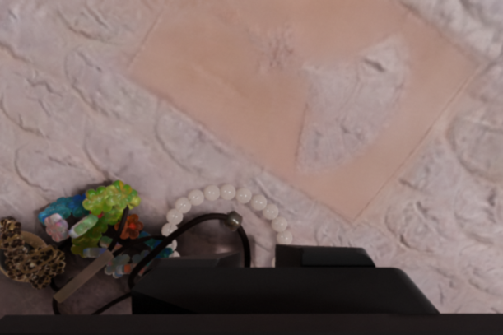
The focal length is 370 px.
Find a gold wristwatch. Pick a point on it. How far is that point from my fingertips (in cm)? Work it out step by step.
Where the fingertips would meet: pixel (258, 261), depth ~ 17.5 cm
Gold wristwatch: pixel (26, 260), depth ~ 17.3 cm
Forward = object depth - fingertip depth = 17.3 - 17.5 = -0.2 cm
Right of the fingertips ~ -10.9 cm
Down from the fingertips ~ -0.1 cm
Straight-line distance = sqrt(forward**2 + right**2 + down**2) = sqrt((-0.2)**2 + (-10.9)**2 + (-0.1)**2) = 10.9 cm
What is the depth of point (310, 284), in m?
0.090
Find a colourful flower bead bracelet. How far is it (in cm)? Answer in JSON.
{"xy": [105, 207], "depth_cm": 16.5}
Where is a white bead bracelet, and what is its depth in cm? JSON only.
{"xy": [258, 200], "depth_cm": 17.8}
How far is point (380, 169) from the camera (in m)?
0.182
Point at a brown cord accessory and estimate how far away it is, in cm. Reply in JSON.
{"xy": [106, 257], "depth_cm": 16.7}
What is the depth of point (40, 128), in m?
0.175
